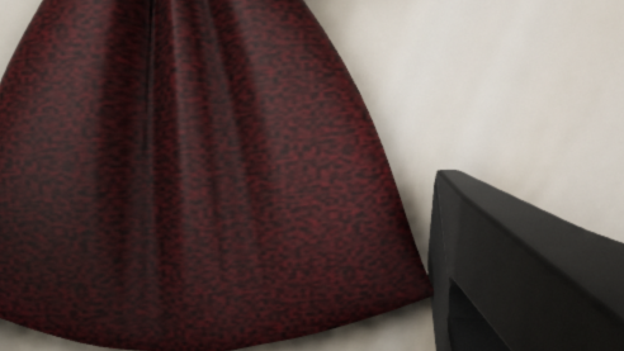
1. how far away is the spot at [260, 241] from the dark red bow tie seen at [235, 226]
0.4 cm
2. Is the dark red bow tie seen at [235, 226] more distant from the camera than 23 cm?
(A) Yes (B) No
B
3. How far away from the viewer does the spot at [618, 81] sit?
(A) 23.3 cm (B) 5.7 cm (C) 11.5 cm
C
4. I'm trying to figure out if the spot at [260, 241] or the spot at [537, 229] is closer to the camera. Which?
(A) the spot at [537, 229] (B) the spot at [260, 241]
A
5. Depth reading at the spot at [204, 129]?
(A) 4.8 cm (B) 10.4 cm
B
6. How far back from the lens is the spot at [571, 27]?
(A) 11.5 cm (B) 6.2 cm
A
